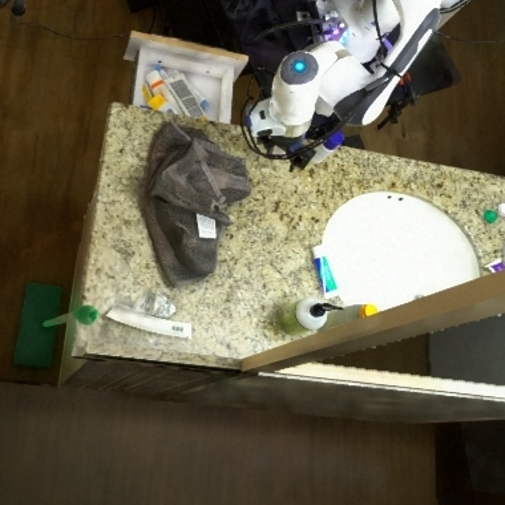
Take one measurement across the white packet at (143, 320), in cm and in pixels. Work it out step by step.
Real span ≈ 17.4 cm
Opposite edges: (110, 310), (191, 334)
Span in the image = √((191 − 110)² + (334 − 310)²) = 84 px
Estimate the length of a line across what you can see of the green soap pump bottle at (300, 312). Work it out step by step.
Real span ≈ 6.4 cm
Opposite edges: (296, 301), (308, 332)
Span in the image = √((308 − 296)² + (332 − 301)²) = 33 px
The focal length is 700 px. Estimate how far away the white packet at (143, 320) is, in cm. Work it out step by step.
Depth = focal length × real span / span in the image = 700 × 17.4 / 84 = 145.0 cm
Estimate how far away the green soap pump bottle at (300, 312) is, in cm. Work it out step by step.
Depth = focal length × real span / span in the image = 700 × 6.4 / 33 = 135.8 cm
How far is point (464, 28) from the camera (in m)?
3.113
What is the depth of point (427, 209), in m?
1.772
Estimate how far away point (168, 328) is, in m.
1.433
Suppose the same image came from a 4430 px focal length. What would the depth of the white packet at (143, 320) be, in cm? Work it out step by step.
Depth = focal length × real span / span in the image = 4430 × 17.4 / 84 = 917.6 cm
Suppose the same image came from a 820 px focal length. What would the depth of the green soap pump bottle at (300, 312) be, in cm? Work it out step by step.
Depth = focal length × real span / span in the image = 820 × 6.4 / 33 = 159.0 cm
